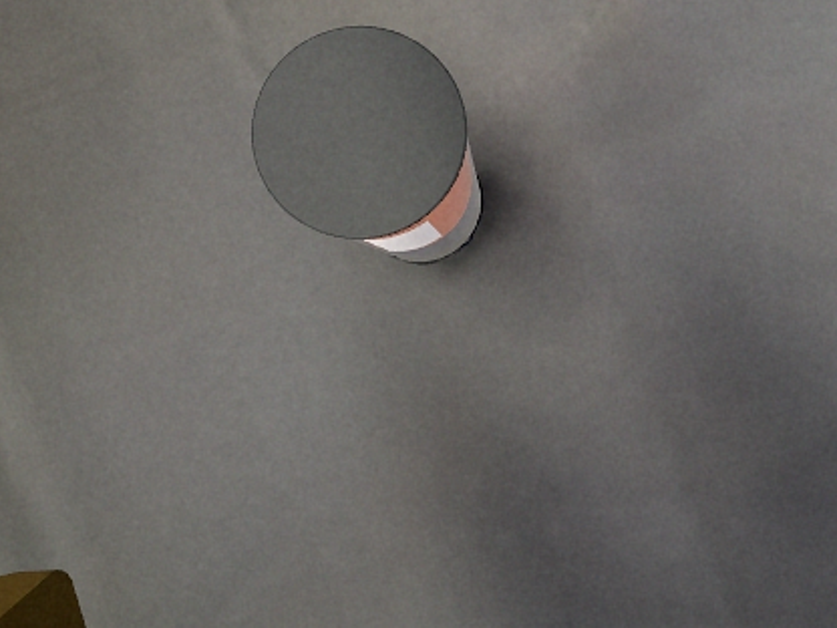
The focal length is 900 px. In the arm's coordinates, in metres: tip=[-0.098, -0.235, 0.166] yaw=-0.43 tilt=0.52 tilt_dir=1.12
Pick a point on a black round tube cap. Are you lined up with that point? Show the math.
Black round tube cap: pixel (316, 135)
Where the gripper would land: (504, 389)
Offset right in the picture ~ -0.035 m
Offset up in the picture ~ 0.062 m
Picture right, in the arm's axes = (cos(yaw), sin(yaw)) = (cos(-0.43), sin(-0.43)) = (0.909, -0.417)
Picture up, in the arm's axes = (-sin(yaw), cos(yaw)) = (0.417, 0.909)
Move = offset right * picture right + offset up * picture up = -0.035 * (0.909, -0.417) + 0.062 * (0.417, 0.909) = (-0.006, 0.071) m
Target = tip + move = (-0.098, -0.235) + (-0.006, 0.071) = (-0.104, -0.164) m
Distance to move = sqrt((-0.006)**2 + 0.071**2) = 0.071 m
Lined up (within 0.02 m)? 0.071 >= 0.02, so no
